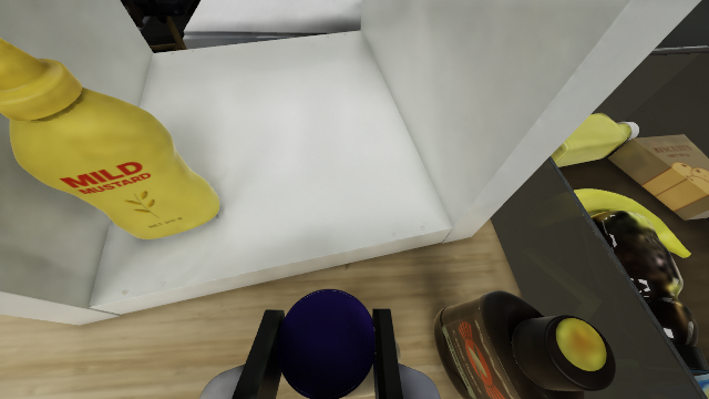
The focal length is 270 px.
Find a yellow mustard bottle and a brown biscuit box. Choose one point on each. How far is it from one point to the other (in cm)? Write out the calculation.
Yellow mustard bottle: at (64, 150), depth ~ 15.9 cm
Brown biscuit box: at (663, 165), depth ~ 32.2 cm
Gap in the image plane ~ 53.9 cm
Depth gap = 32.2 - 15.9 = 16.3 cm
Straight-line distance = sqrt(gap in the image plane**2 + depth gap**2) = sqrt(53.9**2 + 16.3**2) = 56.3 cm
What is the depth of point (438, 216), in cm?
28.1
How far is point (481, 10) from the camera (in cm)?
17.7
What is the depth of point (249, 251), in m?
0.259
